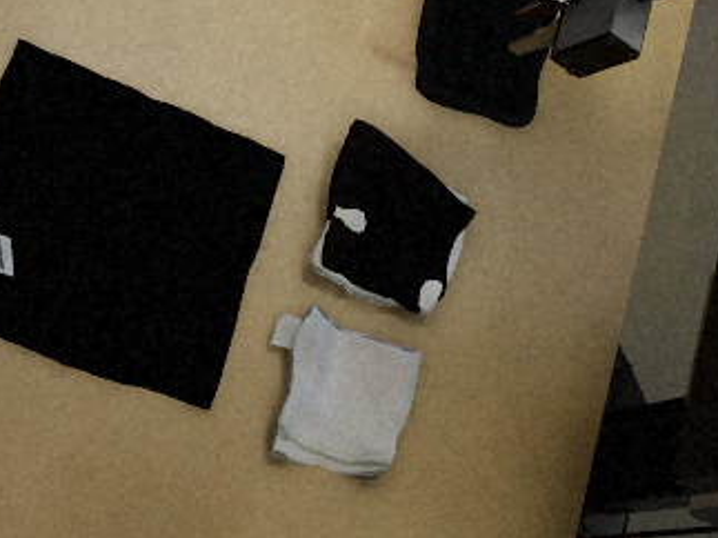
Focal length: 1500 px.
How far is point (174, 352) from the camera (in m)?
1.580
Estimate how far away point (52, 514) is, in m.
1.507
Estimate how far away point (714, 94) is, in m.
2.911
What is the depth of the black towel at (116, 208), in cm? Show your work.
Physical size ~ 30.7 cm
Edge pixels: (66, 366), (152, 98)
Size in the image = sqrt((152 - 66)**2 + (366 - 98)**2) = 281 px
Depth = focal length * physical size / size in the image = 1500 * 30.7 / 281 = 163.9 cm
